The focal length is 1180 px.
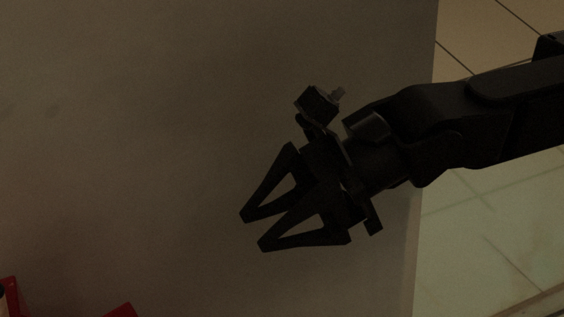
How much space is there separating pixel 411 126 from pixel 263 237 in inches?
6.32

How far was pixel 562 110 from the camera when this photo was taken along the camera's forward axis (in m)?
1.103

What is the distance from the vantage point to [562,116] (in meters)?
1.110

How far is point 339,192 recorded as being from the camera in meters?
1.001

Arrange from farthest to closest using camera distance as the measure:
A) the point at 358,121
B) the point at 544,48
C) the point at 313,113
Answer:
the point at 544,48 > the point at 358,121 > the point at 313,113

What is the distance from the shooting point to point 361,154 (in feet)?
3.373

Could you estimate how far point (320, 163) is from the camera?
3.377 ft

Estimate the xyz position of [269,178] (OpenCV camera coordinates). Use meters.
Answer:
(-0.012, 0.017, 1.052)

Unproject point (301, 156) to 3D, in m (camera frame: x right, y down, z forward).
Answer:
(0.018, -0.002, 1.070)

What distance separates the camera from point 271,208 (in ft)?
3.505

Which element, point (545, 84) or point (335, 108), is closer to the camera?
point (335, 108)

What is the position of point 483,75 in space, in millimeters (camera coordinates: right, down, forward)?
(183, -75, 1076)

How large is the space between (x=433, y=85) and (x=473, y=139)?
0.062 meters

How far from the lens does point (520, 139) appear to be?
1088 millimetres

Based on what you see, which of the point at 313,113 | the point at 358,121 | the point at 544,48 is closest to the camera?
the point at 313,113

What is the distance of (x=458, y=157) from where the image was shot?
1044 millimetres

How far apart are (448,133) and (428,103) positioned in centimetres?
3.6

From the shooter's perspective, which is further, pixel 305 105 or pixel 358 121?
pixel 358 121

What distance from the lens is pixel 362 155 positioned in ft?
3.372

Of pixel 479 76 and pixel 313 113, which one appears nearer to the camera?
pixel 313 113

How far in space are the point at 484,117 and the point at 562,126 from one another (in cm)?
11.8

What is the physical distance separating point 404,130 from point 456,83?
0.078m

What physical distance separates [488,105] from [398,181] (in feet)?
0.344
